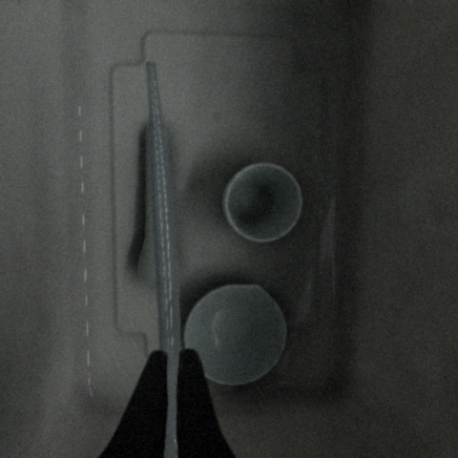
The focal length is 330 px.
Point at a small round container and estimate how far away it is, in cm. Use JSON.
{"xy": [265, 193], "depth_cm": 21.7}
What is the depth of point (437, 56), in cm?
15.7
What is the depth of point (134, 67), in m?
0.207
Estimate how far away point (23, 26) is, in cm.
15.0
